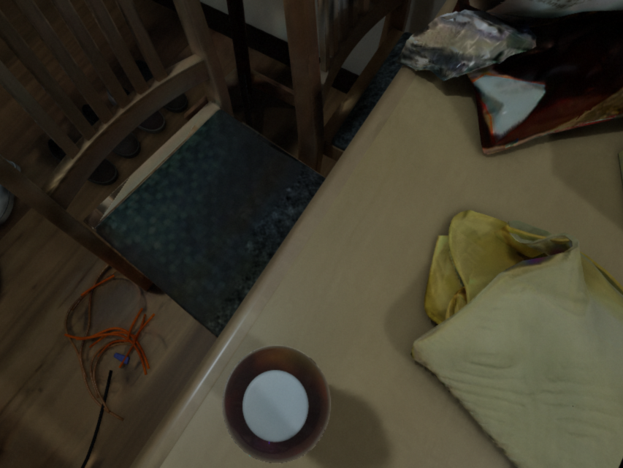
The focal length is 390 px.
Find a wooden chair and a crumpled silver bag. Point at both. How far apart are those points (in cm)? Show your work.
Wooden chair: pixel (186, 191), depth: about 78.2 cm
Crumpled silver bag: pixel (482, 36), depth: about 44.2 cm
Difference in the image plane: about 43.6 cm
Depth difference = 78.2 - 44.2 = 34.0 cm
Total distance = sqrt(difference in the image plane^2 + depth difference^2) = sqrt(43.6^2 + 34.0^2) = 55.3 cm
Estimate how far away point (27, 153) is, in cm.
139.1
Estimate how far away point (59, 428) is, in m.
1.061
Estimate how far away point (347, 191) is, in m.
0.454
